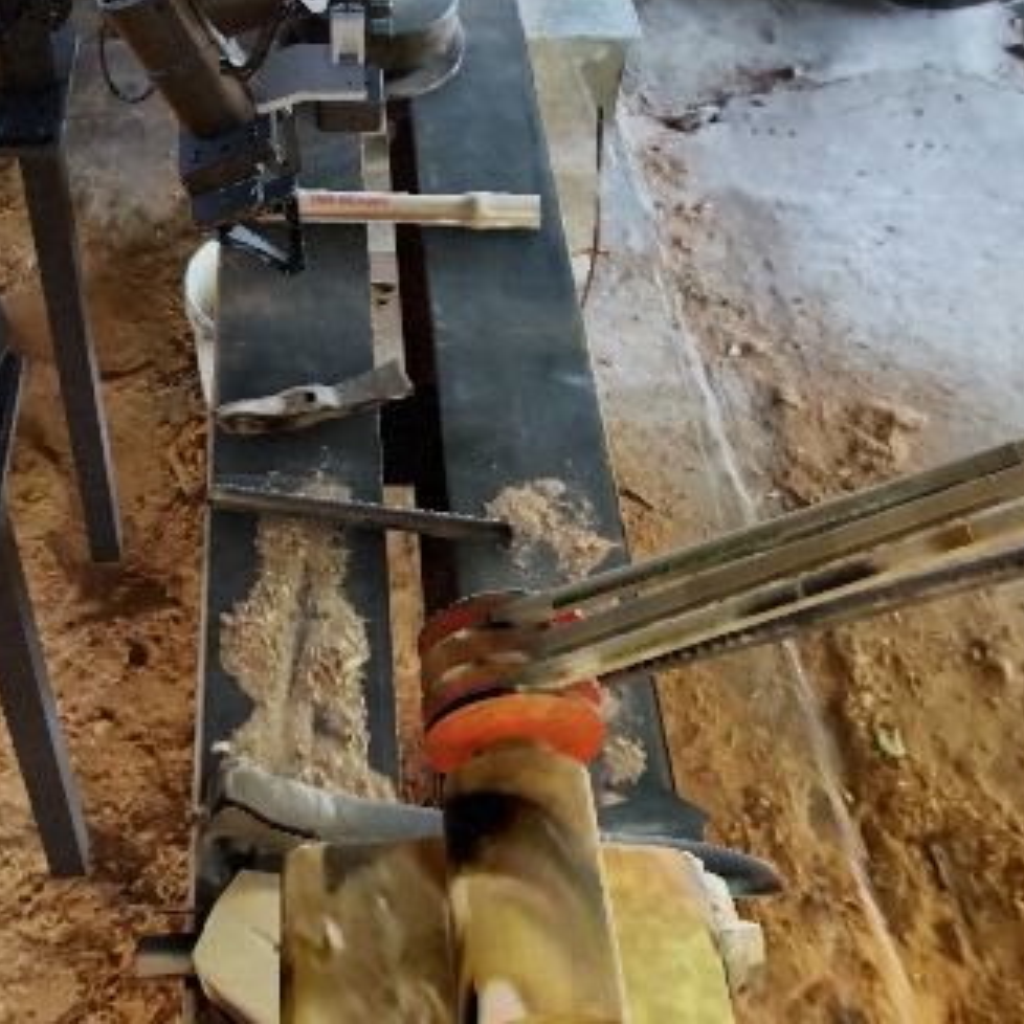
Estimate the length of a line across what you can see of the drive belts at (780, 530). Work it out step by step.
Physical span: about 24.7 cm
Edge pixels: (498, 621), (1020, 454)
Span in pixels = sqrt((1020 - 498)^2 + (621 - 454)^2) = 548 px
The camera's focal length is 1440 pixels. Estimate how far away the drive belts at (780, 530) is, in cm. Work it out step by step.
Distance = focal length * physical span / span in pixels = 1440 * 24.7 / 548 = 64.9 cm
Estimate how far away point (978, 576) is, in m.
0.69
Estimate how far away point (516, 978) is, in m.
0.60
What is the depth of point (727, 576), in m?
0.65
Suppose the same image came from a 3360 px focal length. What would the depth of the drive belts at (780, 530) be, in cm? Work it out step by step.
Distance = focal length * physical span / span in pixels = 3360 * 24.7 / 548 = 151.4 cm
